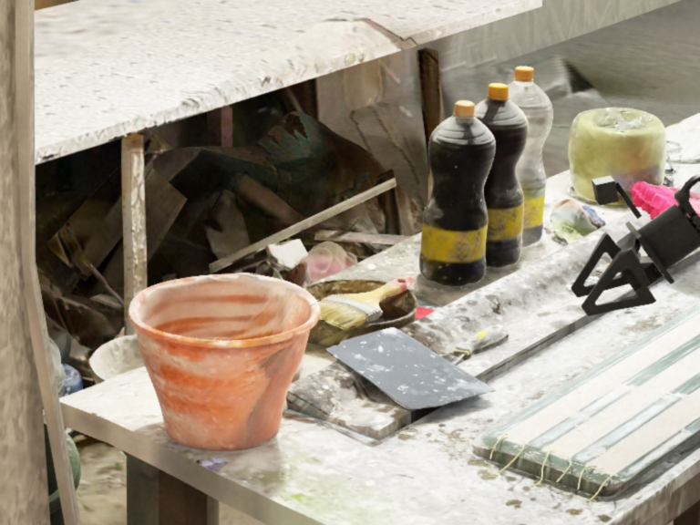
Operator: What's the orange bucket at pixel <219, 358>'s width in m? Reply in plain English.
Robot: Just about 0.20 meters.
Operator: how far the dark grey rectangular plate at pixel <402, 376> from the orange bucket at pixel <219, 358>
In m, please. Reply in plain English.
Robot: It comes to 0.36 meters.
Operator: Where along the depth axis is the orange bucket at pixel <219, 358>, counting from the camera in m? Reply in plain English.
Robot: Roughly 2.42 meters from the viewpoint.
